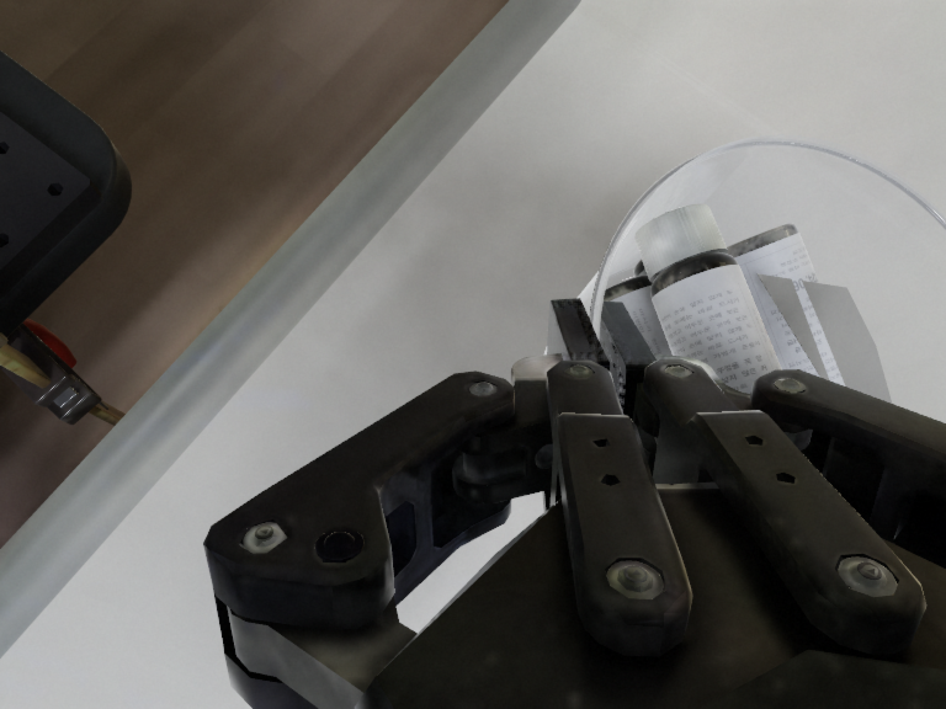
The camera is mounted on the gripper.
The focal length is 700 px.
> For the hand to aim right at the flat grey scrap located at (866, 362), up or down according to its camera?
Down
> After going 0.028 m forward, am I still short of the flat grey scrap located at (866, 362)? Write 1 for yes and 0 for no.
0
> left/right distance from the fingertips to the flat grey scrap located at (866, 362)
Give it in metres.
0.085 m right
